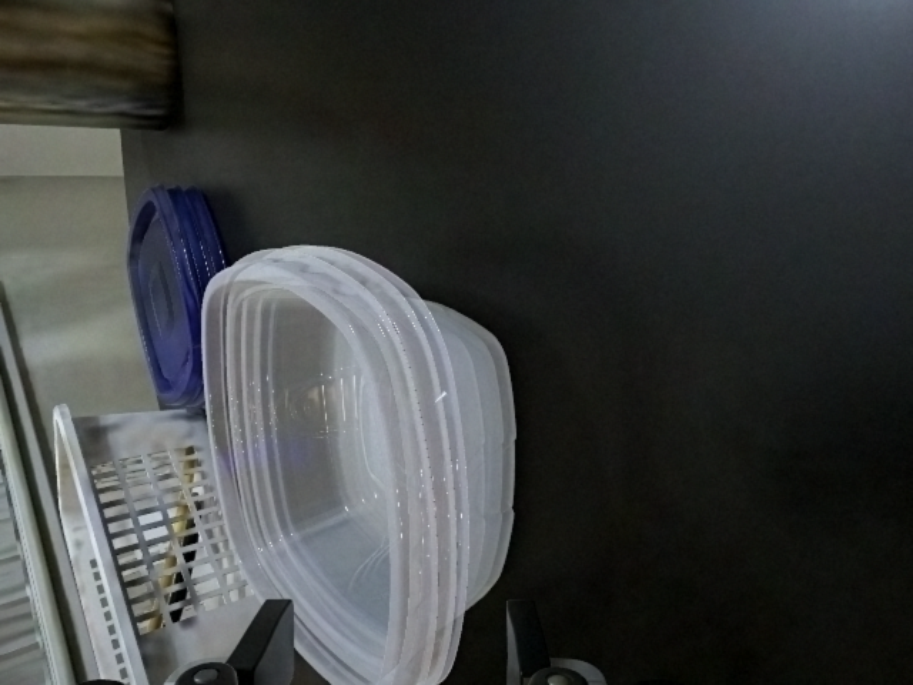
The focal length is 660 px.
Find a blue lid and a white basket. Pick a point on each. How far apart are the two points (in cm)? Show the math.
Blue lid: at (151, 267), depth ≈ 57.0 cm
White basket: at (92, 440), depth ≈ 54.7 cm
Gap across the image ≈ 15.1 cm
Depth gap = 57.0 − 54.7 = 2.3 cm
Distance = √(gap across the image² + depth gap²) = √(15.1² + 2.3²) = 15.3 cm
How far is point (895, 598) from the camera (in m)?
0.164
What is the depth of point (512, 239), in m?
0.253
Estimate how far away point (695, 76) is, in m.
0.185
